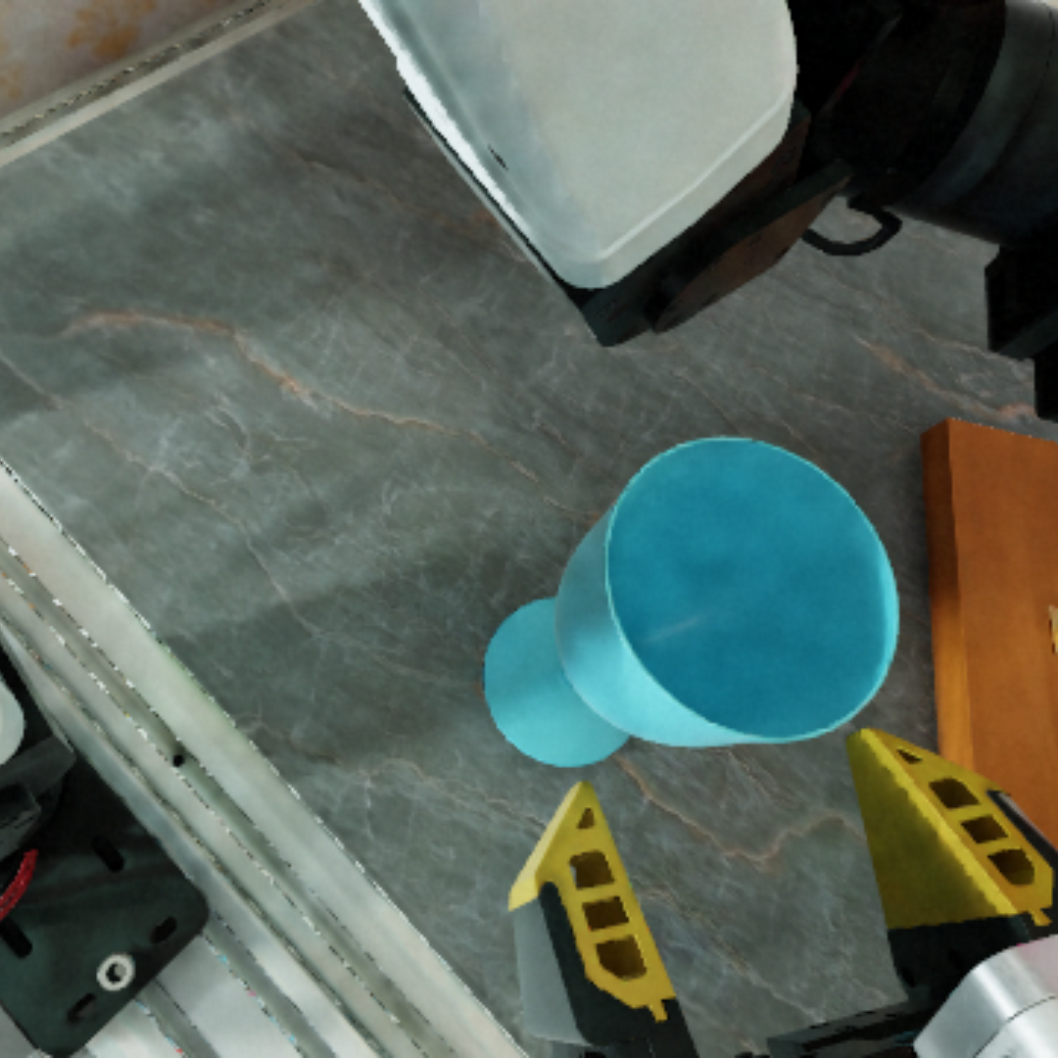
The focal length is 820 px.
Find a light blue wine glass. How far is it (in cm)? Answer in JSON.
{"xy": [733, 642], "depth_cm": 28.6}
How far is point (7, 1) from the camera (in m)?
0.44
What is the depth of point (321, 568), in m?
0.37
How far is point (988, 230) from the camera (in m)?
0.23
